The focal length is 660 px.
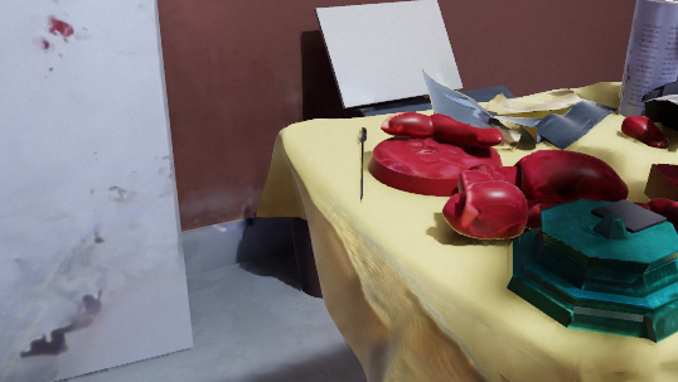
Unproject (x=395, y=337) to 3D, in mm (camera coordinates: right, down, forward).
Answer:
(43, 111, 497)

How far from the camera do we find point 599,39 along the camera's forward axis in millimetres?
2253

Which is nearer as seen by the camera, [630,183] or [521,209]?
[521,209]

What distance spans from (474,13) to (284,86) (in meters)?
0.646

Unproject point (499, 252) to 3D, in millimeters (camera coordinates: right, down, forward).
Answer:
(131, 50, 525)

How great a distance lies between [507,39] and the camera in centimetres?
206.3

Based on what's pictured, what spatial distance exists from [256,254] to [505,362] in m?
1.550

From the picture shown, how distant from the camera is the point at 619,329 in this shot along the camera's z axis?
422 millimetres

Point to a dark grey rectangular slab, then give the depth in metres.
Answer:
(637, 217), 0.479 metres

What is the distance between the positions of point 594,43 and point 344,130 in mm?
1765

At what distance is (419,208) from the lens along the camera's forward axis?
0.599 meters

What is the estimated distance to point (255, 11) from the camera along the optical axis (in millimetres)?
1665

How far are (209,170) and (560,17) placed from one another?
125.2 cm

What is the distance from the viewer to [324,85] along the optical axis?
1.830 meters

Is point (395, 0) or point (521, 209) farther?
point (395, 0)

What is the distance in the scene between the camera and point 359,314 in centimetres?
53.8

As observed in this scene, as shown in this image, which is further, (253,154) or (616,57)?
(616,57)

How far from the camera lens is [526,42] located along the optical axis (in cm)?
210.3
